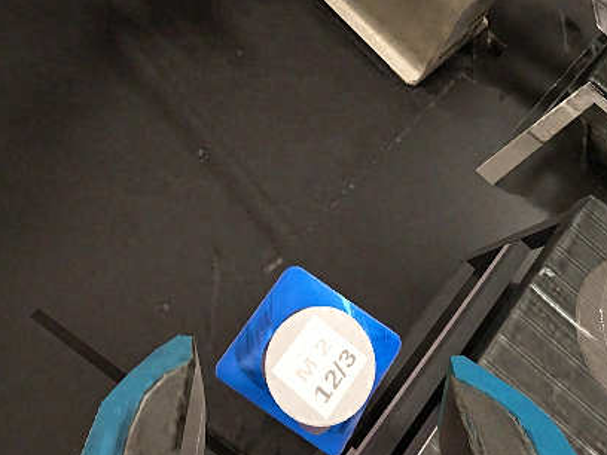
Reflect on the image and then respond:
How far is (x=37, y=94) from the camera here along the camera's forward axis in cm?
37.4

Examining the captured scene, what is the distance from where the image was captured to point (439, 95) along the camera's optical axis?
43.4 centimetres

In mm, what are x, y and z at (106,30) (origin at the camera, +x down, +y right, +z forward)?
(-192, -191, 400)

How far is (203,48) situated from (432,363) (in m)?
0.355

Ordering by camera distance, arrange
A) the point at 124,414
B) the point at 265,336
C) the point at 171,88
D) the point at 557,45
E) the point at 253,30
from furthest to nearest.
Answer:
1. the point at 557,45
2. the point at 253,30
3. the point at 171,88
4. the point at 265,336
5. the point at 124,414

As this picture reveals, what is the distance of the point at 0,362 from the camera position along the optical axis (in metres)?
0.313

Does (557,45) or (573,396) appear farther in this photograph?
(557,45)

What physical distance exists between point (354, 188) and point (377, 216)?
34 millimetres

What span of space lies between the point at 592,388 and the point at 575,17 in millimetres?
494

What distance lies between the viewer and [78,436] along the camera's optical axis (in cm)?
30.7

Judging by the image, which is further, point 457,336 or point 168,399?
point 457,336

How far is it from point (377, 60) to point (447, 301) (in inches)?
10.31

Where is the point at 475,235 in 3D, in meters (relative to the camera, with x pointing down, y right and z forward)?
(0.007, 0.167, 0.393)

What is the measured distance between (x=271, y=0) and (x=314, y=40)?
0.218ft

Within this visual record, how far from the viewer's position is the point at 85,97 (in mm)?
379

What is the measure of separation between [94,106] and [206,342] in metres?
0.235

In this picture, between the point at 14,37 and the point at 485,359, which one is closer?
the point at 485,359

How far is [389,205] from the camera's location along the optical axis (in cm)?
38.9

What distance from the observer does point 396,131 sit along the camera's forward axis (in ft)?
1.357

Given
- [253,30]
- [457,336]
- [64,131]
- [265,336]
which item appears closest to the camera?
[265,336]

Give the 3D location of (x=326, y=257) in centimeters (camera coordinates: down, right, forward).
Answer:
(2.6, 2.1, 36.7)

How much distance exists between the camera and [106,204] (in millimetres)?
354

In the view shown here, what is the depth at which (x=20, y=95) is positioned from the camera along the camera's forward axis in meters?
0.371
